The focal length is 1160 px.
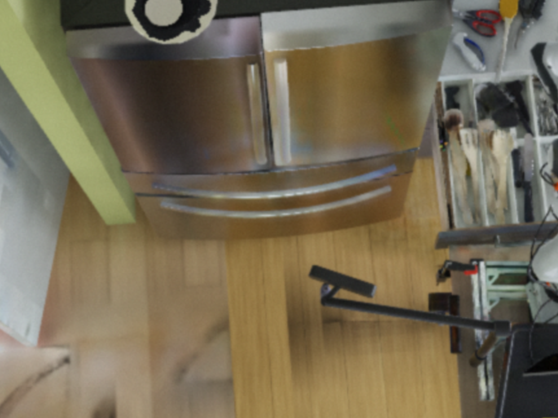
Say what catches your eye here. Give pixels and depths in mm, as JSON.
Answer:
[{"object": "fridge door", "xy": [317, 79], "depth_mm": 2889}]

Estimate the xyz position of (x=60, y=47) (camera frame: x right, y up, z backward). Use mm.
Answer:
(-590, 437, -3165)

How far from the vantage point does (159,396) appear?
4234 millimetres

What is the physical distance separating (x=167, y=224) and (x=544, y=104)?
137.4 cm

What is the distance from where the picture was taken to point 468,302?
3.513m

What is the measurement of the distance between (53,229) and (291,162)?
1.212 meters

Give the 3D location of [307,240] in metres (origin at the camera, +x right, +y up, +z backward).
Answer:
(0.107, -0.117, -4.376)

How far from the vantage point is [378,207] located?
413.0cm

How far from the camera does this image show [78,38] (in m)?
2.722

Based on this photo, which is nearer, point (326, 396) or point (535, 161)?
point (535, 161)

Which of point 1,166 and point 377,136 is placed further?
point 1,166

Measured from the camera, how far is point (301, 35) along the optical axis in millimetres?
2706

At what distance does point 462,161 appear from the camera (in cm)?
360.7

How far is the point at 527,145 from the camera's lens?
3.623m

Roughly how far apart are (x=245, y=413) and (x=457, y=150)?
1292 mm

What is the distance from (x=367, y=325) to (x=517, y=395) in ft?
3.571

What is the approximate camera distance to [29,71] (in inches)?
117.21

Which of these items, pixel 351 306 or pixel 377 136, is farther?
pixel 377 136
